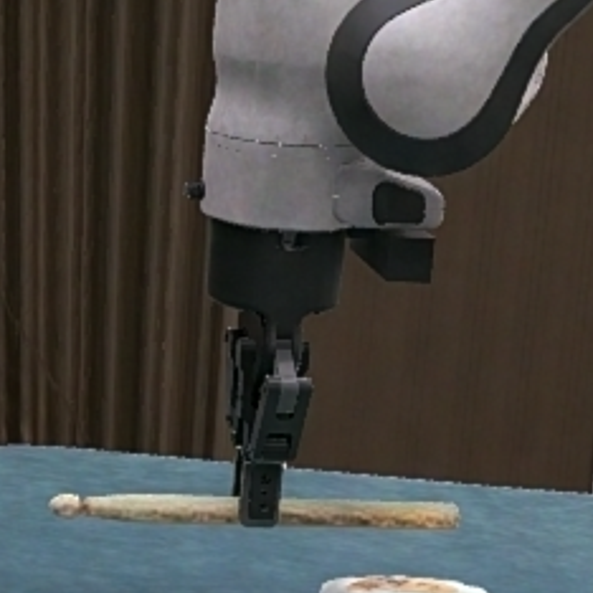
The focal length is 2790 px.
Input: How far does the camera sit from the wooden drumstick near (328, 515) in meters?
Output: Roughly 1.58 m
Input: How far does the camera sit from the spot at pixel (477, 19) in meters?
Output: Roughly 1.38 m
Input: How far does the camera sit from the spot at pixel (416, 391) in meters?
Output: Roughly 2.49 m
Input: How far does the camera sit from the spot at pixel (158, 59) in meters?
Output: Roughly 2.17 m
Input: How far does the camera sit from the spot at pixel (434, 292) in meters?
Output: Roughly 2.48 m
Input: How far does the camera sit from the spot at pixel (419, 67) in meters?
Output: Roughly 1.38 m
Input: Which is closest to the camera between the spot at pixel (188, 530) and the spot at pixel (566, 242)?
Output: The spot at pixel (188, 530)
